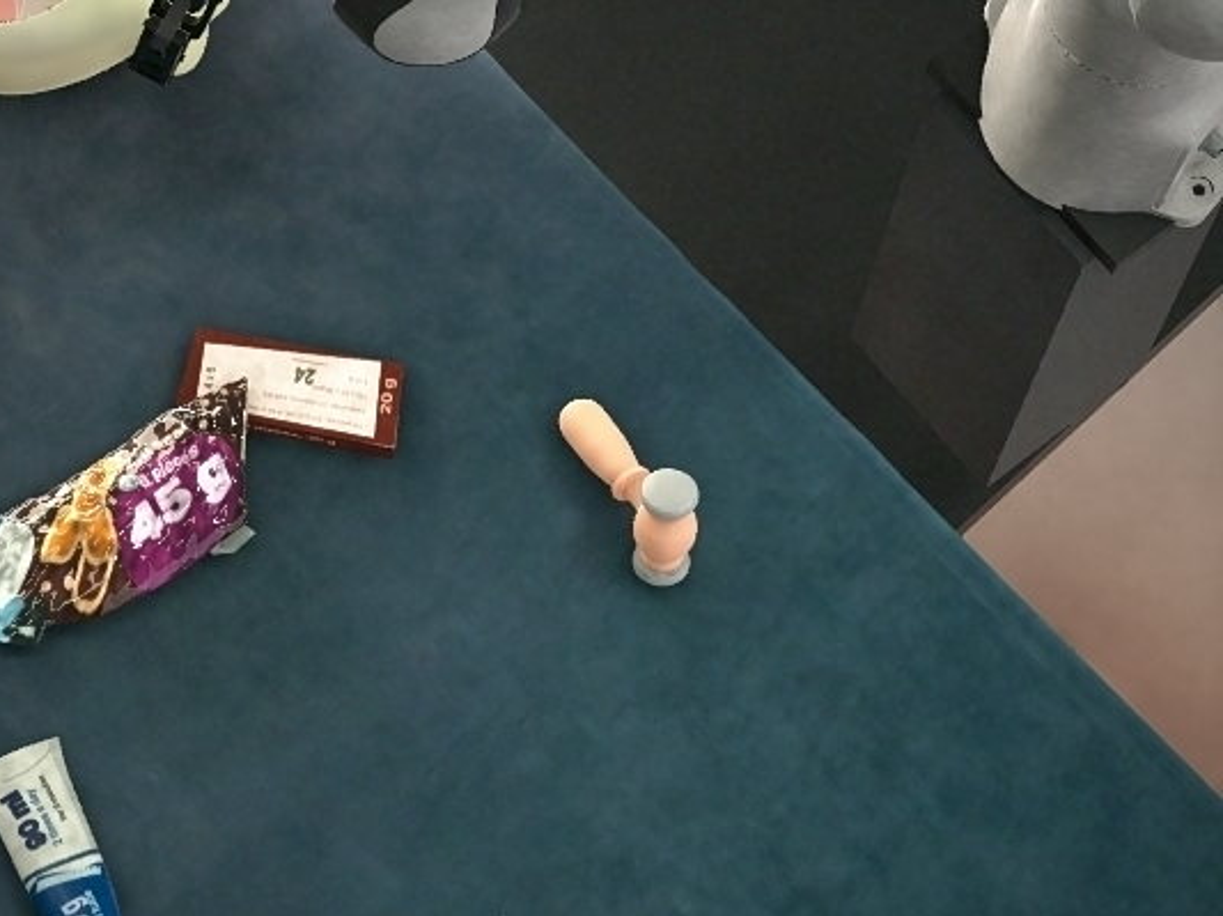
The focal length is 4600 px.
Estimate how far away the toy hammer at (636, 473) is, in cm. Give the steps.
Real span: about 10.7 cm
Edge pixels: (602, 408), (688, 569)
Span in pixels = sqrt((688 - 602)^2 + (569 - 408)^2) = 183 px
Depth = focal length * real span / span in pixels = 4600 * 10.7 / 183 = 269.0 cm
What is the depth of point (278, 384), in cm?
266.1
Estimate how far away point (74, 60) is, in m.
2.713
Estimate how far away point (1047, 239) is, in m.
2.763
